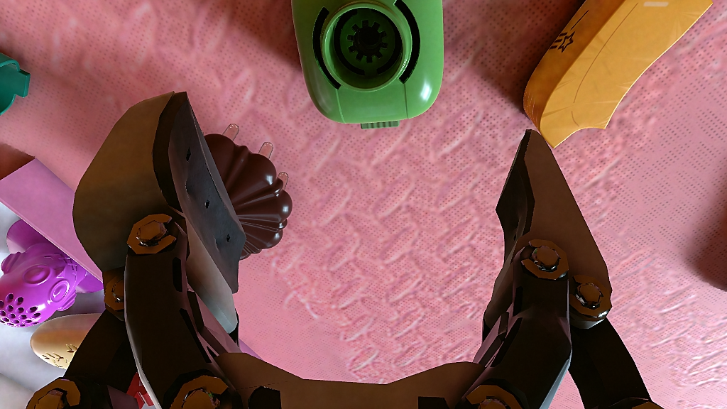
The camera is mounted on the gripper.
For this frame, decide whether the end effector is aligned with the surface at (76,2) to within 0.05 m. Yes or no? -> No.
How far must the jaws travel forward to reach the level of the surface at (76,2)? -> 0.063 m.
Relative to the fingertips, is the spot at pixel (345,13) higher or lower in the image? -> Higher.
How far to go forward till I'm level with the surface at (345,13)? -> 0.050 m.
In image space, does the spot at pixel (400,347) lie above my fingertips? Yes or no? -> No.
